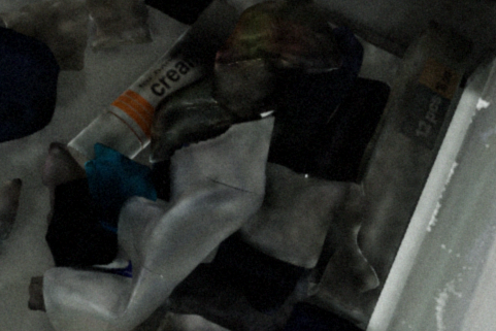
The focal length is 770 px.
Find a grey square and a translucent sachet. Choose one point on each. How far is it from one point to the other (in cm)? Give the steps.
Grey square: pixel (294, 224), depth ~ 36.1 cm
Translucent sachet: pixel (108, 2), depth ~ 46.4 cm
Offset across the image ~ 16.2 cm
Depth offset = 46.4 - 36.1 = 10.3 cm
Distance = sqrt(offset across the image**2 + depth offset**2) = sqrt(16.2**2 + 10.3**2) = 19.2 cm
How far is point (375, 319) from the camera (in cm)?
41.9
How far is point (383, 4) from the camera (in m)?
0.46
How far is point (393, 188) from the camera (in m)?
0.41
